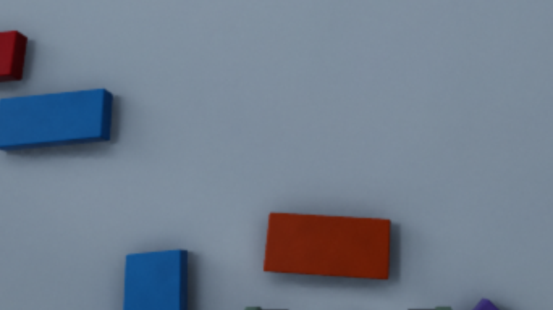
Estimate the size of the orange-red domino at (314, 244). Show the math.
Actual size ≈ 4.3 cm
Edge pixels: (267, 242), (389, 249)
Apparent size = √((389 − 267)² + (249 − 242)²) = 122 px
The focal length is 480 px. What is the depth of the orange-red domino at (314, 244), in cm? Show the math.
Distance from the camera = focal length × actual size ÷ apparent size = 480 × 4.3 ÷ 122 = 16.9 cm
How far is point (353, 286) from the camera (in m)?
0.173
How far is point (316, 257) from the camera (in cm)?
17.0
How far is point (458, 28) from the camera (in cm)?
20.2
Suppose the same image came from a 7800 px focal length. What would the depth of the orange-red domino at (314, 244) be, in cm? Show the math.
Distance from the camera = focal length × actual size ÷ apparent size = 7800 × 4.3 ÷ 122 = 274.9 cm
